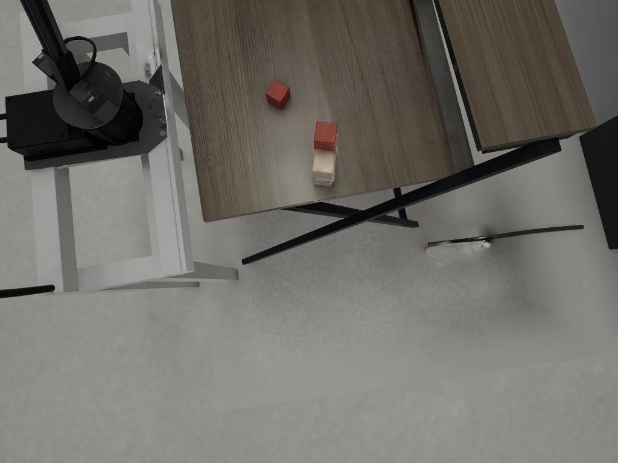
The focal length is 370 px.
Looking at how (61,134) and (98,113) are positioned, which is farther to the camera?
(61,134)

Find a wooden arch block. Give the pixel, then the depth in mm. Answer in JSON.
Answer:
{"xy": [323, 169], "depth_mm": 521}

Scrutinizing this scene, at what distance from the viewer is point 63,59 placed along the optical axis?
459 millimetres

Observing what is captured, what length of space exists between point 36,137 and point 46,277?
0.22 metres

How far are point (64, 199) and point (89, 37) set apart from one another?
31.8 centimetres

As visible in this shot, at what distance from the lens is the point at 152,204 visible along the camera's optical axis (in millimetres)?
647

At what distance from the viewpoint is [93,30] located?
0.69 m

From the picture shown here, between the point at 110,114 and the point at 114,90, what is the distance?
41mm

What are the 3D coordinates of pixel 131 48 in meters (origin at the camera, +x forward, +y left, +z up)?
(0.689, 0.333, 0.344)

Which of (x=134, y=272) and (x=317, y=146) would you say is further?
(x=134, y=272)

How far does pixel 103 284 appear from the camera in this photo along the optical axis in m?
0.63

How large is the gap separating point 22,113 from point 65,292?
288mm

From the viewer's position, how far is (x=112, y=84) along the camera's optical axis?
0.54 metres

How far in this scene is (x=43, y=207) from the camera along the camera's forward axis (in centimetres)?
60.8

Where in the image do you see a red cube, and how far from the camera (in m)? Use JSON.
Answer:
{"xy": [321, 139], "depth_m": 0.494}

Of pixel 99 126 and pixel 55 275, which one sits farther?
pixel 55 275

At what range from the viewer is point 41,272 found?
1.945ft

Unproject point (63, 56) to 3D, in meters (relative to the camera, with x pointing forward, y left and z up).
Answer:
(0.457, 0.306, 0.218)

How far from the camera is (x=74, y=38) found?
54.2 cm
